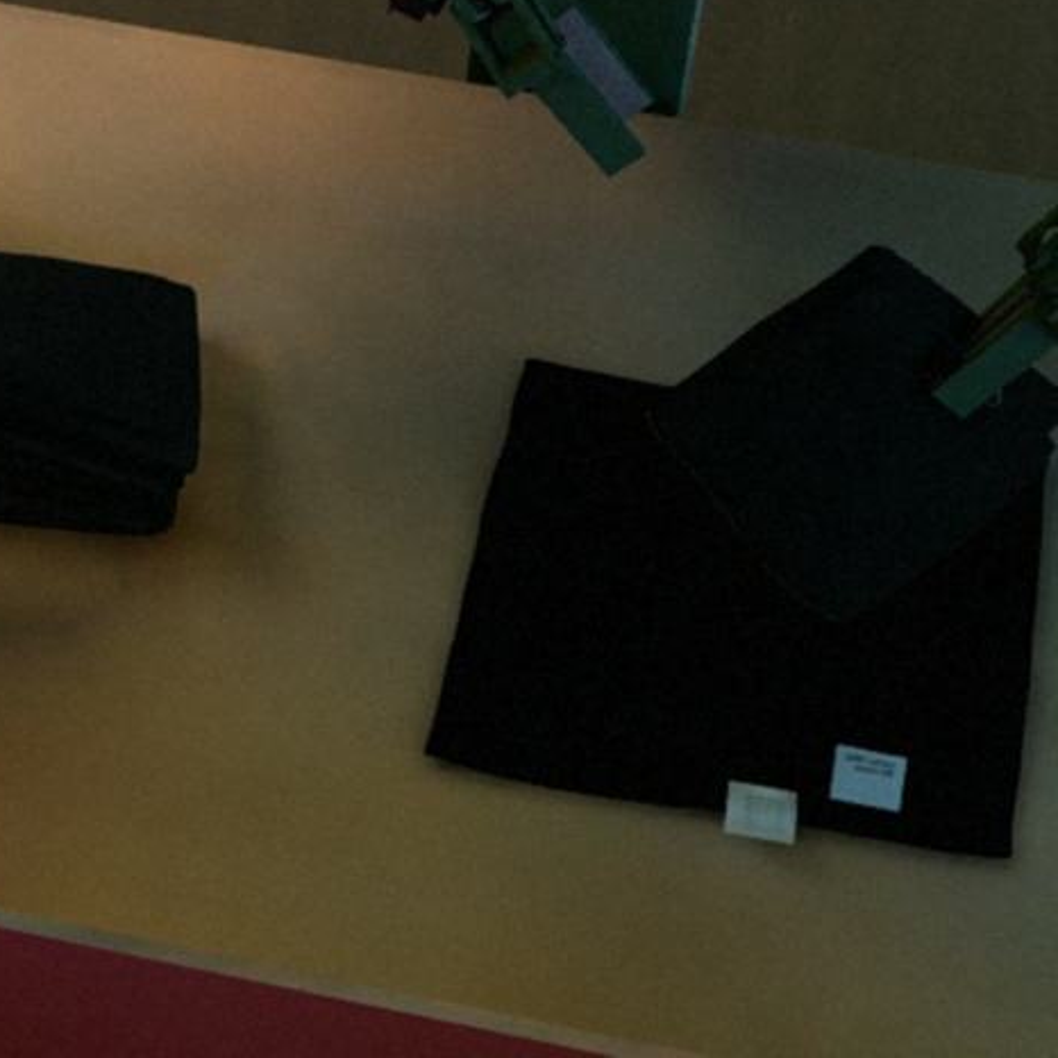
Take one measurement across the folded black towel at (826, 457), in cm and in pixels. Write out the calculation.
True size ≈ 15.4 cm
Edges: (737, 531), (964, 345)
Size in the image = √((964 - 737)² + (531 - 345)²) = 293 px
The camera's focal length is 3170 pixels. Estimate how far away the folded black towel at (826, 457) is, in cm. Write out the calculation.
Distance from the camera = focal length × true size / size in the image = 3170 × 15.4 / 293 = 166.6 cm
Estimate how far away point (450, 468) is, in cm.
185.5
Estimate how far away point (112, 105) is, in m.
2.071
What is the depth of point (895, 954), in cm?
162.7
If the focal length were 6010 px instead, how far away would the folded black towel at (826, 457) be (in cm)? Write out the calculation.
Distance from the camera = focal length × true size / size in the image = 6010 × 15.4 / 293 = 315.9 cm
